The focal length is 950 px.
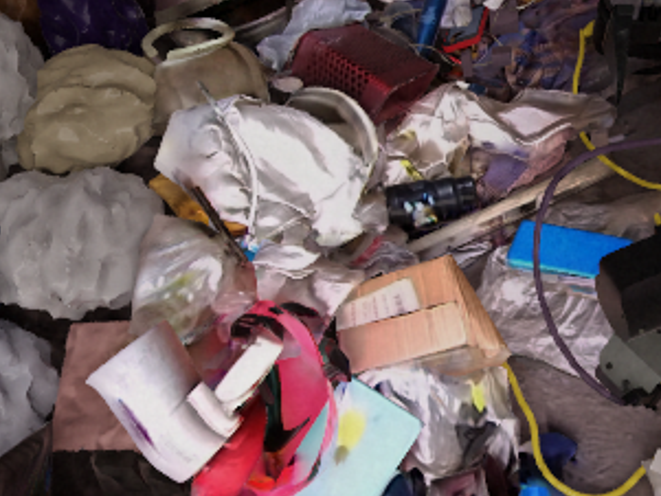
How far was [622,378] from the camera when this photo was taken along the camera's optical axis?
2.649ft

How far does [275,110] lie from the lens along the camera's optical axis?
49.49 inches

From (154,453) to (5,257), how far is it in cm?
31.1

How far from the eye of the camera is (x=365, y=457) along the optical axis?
0.984 metres

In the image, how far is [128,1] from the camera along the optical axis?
1.477m

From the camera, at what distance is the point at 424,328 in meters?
1.030

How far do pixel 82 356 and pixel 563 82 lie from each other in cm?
75.6

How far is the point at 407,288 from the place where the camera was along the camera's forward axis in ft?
3.530

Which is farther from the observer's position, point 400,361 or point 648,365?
point 400,361

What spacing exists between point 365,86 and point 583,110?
0.959ft

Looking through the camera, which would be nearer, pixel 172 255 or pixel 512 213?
pixel 172 255

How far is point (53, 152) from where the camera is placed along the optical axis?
4.251 feet

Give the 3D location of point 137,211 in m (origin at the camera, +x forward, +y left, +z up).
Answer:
(1.175, 0.239, 0.044)

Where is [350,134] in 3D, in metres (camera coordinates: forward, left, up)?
(1.269, -0.026, 0.149)

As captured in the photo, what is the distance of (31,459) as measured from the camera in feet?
3.061

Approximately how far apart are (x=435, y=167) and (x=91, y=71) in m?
0.490
